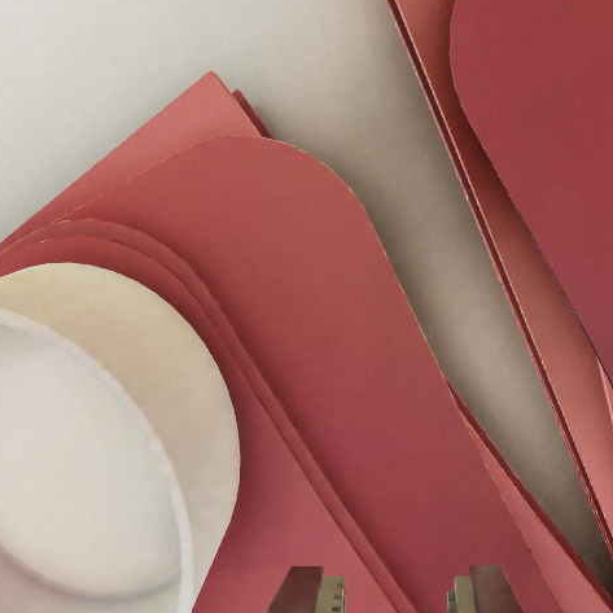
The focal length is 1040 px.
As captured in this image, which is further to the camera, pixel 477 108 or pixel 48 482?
pixel 48 482

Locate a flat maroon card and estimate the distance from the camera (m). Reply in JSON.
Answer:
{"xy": [449, 511], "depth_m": 0.231}

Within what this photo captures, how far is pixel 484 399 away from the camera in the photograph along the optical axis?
26.3 centimetres

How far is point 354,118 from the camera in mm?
255

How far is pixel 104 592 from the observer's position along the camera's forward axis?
0.245 metres

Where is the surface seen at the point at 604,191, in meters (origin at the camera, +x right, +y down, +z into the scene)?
(0.062, -0.024, 0.217)

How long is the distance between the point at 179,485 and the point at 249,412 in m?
0.051

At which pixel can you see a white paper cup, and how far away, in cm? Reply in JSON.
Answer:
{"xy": [22, 552], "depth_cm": 24.6}

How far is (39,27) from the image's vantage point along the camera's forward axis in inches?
10.07

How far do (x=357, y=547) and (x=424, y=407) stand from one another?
3.7 centimetres

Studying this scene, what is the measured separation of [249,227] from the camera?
0.739 ft

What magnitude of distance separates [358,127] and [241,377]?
6.9 centimetres

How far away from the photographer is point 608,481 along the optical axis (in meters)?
0.234

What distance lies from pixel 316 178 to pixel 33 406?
81 mm

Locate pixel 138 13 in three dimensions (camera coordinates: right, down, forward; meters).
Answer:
(-0.038, -0.066, 0.254)

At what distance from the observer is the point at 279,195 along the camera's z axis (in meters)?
0.222

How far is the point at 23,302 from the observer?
7.44 inches
